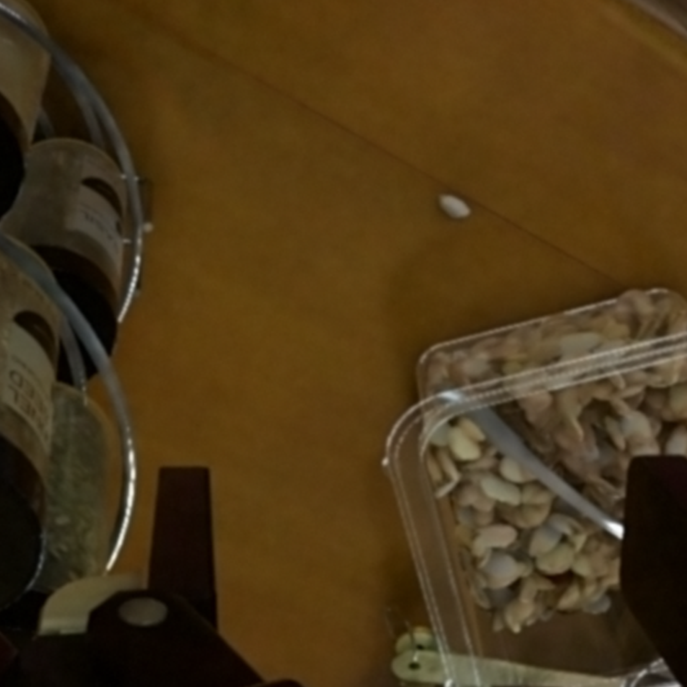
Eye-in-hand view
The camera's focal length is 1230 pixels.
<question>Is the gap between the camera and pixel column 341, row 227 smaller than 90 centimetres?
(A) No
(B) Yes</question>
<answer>B</answer>
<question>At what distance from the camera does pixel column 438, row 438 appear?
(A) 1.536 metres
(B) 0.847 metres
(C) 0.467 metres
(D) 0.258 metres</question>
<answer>C</answer>
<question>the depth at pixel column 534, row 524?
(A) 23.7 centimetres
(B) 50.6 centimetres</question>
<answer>B</answer>
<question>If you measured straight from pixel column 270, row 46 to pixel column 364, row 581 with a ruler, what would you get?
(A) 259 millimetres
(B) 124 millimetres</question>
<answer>A</answer>
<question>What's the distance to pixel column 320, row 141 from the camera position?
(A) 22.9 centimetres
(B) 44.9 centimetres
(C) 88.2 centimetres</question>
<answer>B</answer>
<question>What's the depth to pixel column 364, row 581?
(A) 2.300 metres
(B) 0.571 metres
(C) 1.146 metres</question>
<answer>B</answer>
